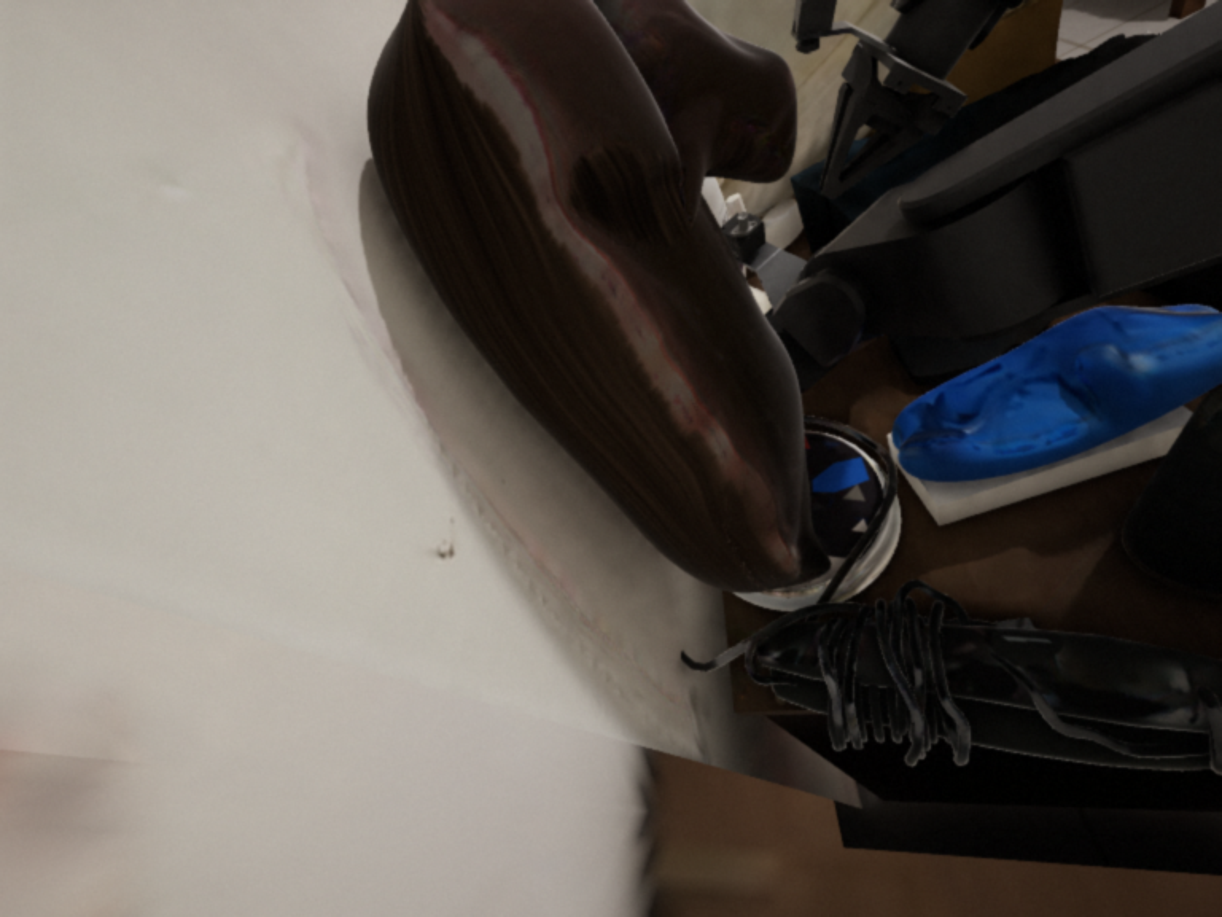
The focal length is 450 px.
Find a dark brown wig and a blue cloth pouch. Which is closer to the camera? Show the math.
Dark brown wig: at (486, 137), depth ≈ 13.9 cm
Blue cloth pouch: at (1173, 349), depth ≈ 22.5 cm
Depths: 13.9 < 22.5
Answer: dark brown wig
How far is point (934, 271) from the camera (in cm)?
20.5
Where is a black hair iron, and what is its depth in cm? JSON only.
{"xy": [1176, 715], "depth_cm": 18.3}
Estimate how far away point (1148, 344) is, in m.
0.230
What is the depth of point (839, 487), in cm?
33.0
